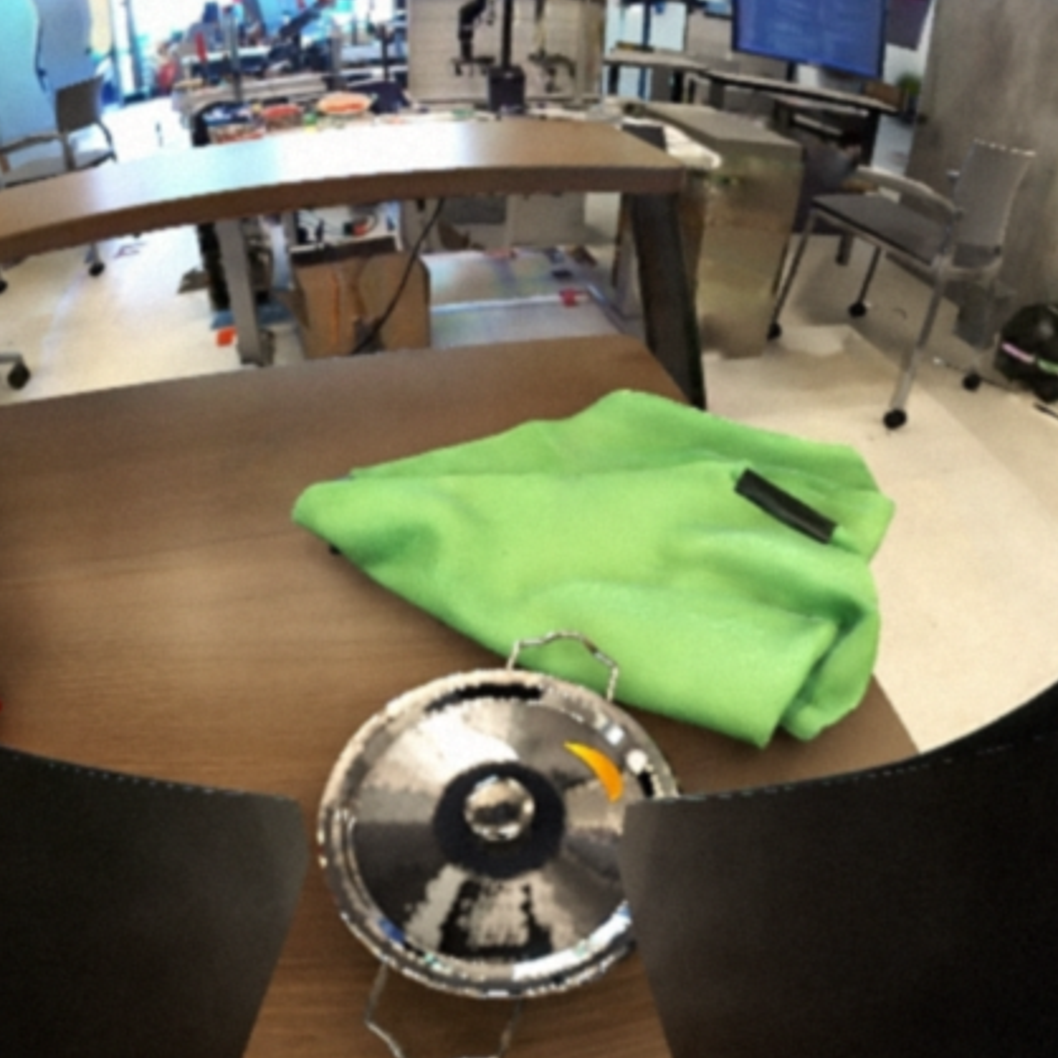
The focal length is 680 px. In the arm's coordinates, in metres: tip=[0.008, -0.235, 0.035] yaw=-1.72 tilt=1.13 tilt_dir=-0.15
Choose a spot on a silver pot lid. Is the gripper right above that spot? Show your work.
Silver pot lid: pixel (545, 909)
Going straight down, the gripper lands at: (469, 946)
Gap right in the picture ≈ 0.019 m
Gap up in the picture ≈ 0.009 m
Picture right, in the arm's axes = (cos(yaw), sin(yaw)) = (cos(-1.72), sin(-1.72)) = (-0.149, -0.989)
Picture up, in the arm's axes = (-sin(yaw), cos(yaw)) = (0.989, -0.149)
Move = gap right × picture right + gap up × picture up = 0.019 × (-0.149, -0.989) + 0.009 × (0.989, -0.149) = (0.006, -0.020) m
New position = tip + move = (0.008, -0.235) + (0.006, -0.020) = (0.014, -0.255) m
Distance to move = √(0.006² + (-0.020)²) = 0.021 m
Lined up (within 0.02 m)? 0.021 ≥ 0.02, so no
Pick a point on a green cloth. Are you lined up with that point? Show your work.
Green cloth: pixel (603, 555)
Going straight down, the gripper lands at: (469, 946)
Gap right in the picture ≈ 0.053 m
Gap up in the picture ≈ 0.156 m
Picture right, in the arm's axes = (cos(yaw), sin(yaw)) = (cos(-1.72), sin(-1.72)) = (-0.149, -0.989)
Picture up, in the arm's axes = (-sin(yaw), cos(yaw)) = (0.989, -0.149)
Move = gap right × picture right + gap up × picture up = 0.053 × (-0.149, -0.989) + 0.156 × (0.989, -0.149) = (0.146, -0.076) m
New position = tip + move = (0.008, -0.235) + (0.146, -0.076) = (0.154, -0.311) m
Distance to move = √(0.146² + (-0.076)²) = 0.165 m
Lined up (within 0.02 m)? 0.165 ≥ 0.02, so no
